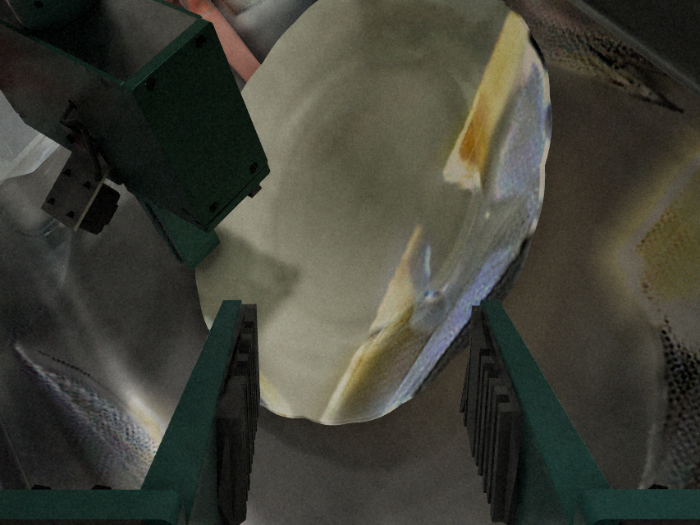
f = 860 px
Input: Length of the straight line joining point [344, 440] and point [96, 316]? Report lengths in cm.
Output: The estimated distance from point [96, 316] to point [344, 440] is 20.7cm.
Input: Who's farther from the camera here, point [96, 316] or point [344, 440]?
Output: Ranking point [96, 316] and point [344, 440] by depth, the farther comes out as point [96, 316].
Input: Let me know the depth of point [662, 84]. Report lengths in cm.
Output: The range from the camera to point [662, 84] is 38.7cm.
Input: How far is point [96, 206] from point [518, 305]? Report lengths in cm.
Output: The real-world distance between point [96, 206] and point [518, 305] is approximately 20.7cm.
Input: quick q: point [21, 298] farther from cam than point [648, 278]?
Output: Yes
